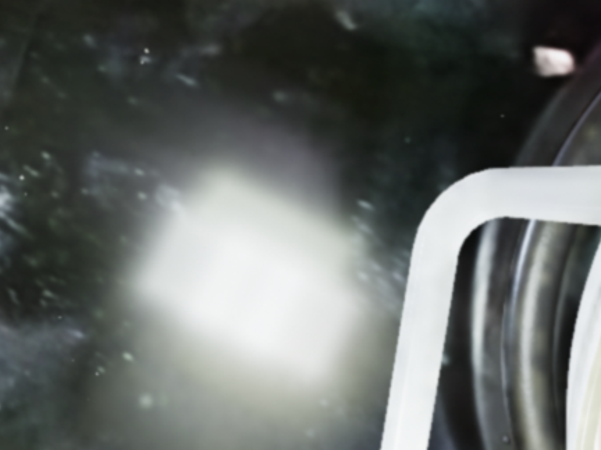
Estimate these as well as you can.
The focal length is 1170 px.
Check whether the distance from the camera to point column 558, row 134 exceeds 50 cm.
Answer: no
please estimate depth for point column 354, row 395
I need it in cm. No need to be exact.
Answer: 32 cm
Find the real distance, not the image one, between point column 380, row 415 and point column 354, row 395. I need it in cm. No need to be exact.
Answer: 1 cm
